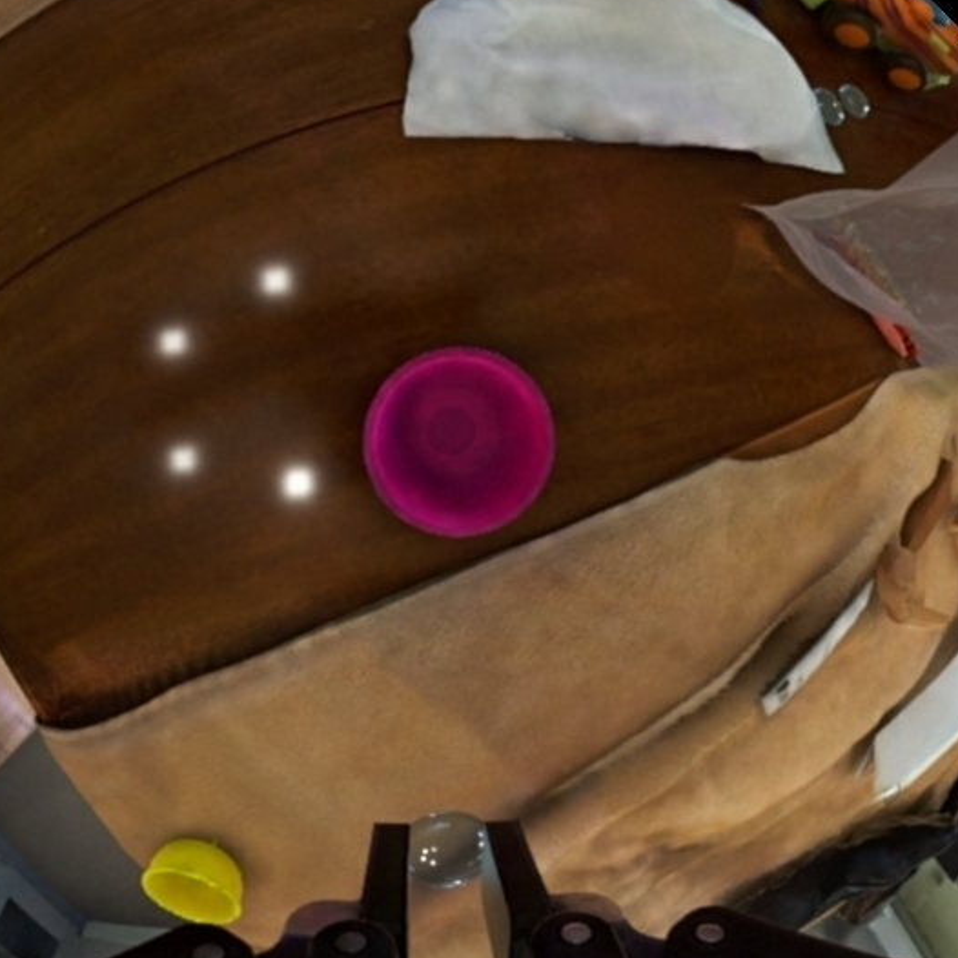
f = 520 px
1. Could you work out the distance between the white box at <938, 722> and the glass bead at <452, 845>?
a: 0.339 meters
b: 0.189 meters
a: 0.339 meters
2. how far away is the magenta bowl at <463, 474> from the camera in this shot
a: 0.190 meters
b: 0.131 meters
a: 0.190 meters
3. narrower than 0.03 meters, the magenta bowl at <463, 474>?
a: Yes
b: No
b: No
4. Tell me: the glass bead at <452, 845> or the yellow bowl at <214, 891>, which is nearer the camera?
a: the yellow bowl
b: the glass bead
b: the glass bead
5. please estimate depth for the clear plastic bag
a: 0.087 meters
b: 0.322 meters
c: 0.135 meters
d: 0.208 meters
a: 0.087 meters
